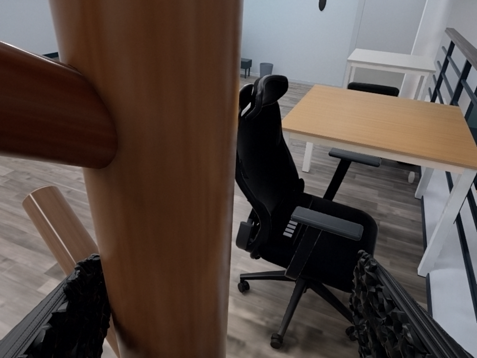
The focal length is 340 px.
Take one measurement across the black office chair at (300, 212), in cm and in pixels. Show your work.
True size ≈ 59.5 cm
Opposite edges: (250, 210), (370, 215)
Size in the image = sqrt((370 - 250)^2 + (215 - 210)^2) = 120 px
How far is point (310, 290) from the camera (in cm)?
188.5
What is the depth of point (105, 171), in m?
0.061
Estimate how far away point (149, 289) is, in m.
0.074
